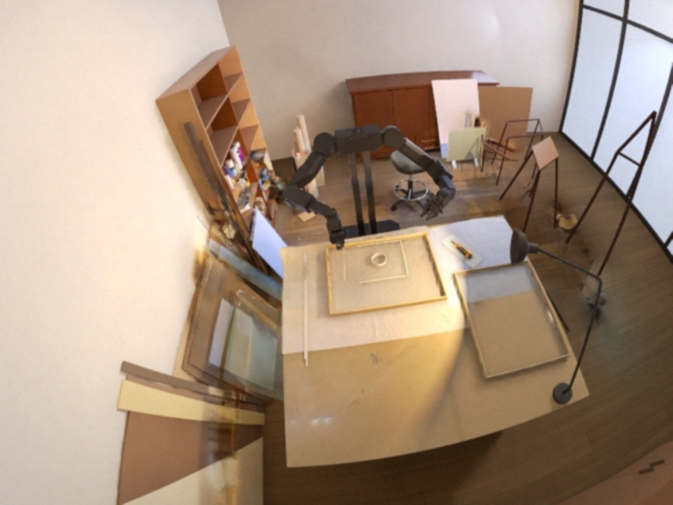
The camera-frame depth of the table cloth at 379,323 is 1.5m.
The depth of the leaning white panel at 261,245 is 2.5m.
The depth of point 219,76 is 2.1m.
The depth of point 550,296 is 2.3m.
